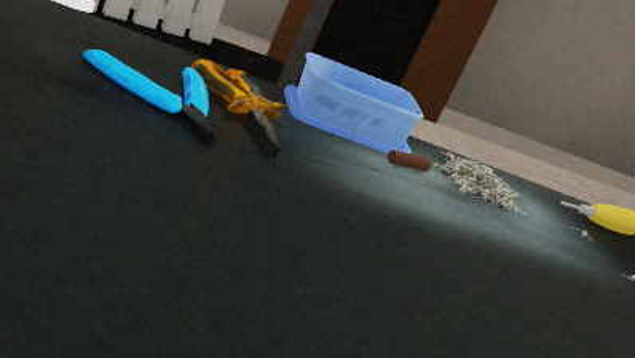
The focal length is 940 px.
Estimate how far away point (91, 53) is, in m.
0.705
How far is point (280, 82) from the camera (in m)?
1.408
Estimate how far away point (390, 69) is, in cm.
132.5
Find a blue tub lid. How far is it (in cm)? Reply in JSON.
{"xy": [291, 98], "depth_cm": 83.4}
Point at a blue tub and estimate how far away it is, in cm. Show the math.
Location: (319, 82)
Opposite edges: (300, 80), (414, 124)
Span in pixels = sqrt((414 - 300)^2 + (124 - 80)^2) = 122 px
Real span: about 11.0 cm
Distance from the camera = focal length * real span / span in pixels = 940 * 11.0 / 122 = 84.8 cm
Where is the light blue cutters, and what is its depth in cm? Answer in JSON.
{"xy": [200, 103], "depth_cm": 71.2}
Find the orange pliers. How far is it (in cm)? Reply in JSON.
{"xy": [241, 93], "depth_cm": 75.2}
